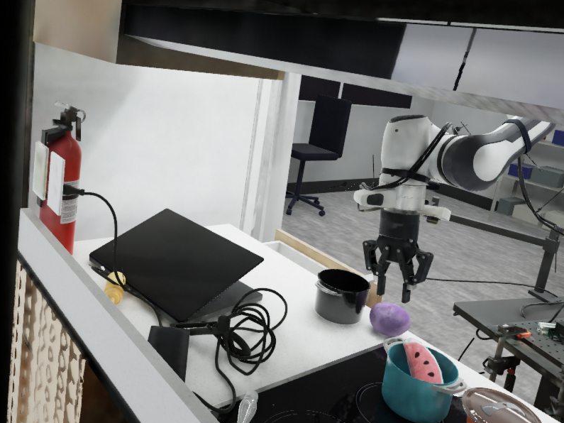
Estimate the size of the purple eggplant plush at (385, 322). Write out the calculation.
Actual span ~ 7.0 cm
Edges: (377, 331), (401, 307)
Span in the image = sqrt((401 - 377)**2 + (331 - 307)**2) = 34 px
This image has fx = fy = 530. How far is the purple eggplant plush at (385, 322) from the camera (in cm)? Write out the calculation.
Distance from the camera = focal length * actual span / span in the image = 530 * 7.0 / 34 = 109.1 cm
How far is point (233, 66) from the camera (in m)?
0.96
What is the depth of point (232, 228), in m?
1.62
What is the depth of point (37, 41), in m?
1.13
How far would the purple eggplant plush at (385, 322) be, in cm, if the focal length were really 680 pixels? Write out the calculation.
Distance from the camera = focal length * actual span / span in the image = 680 * 7.0 / 34 = 140.0 cm
